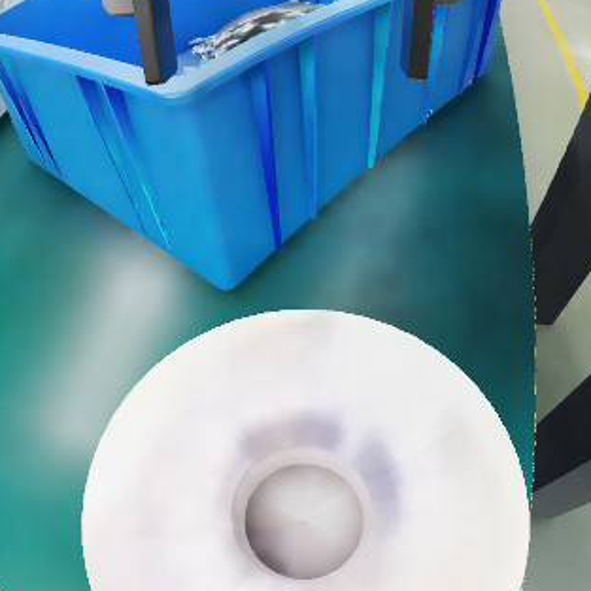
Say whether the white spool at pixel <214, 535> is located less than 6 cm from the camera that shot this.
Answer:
no
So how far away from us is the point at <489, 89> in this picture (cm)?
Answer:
about 49.9 cm
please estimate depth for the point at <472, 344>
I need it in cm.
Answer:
about 31.1 cm
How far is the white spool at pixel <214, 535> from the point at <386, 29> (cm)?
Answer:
about 31.5 cm
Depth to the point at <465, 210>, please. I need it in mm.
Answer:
about 383 mm
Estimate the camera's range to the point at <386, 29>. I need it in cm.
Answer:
about 29.5 cm
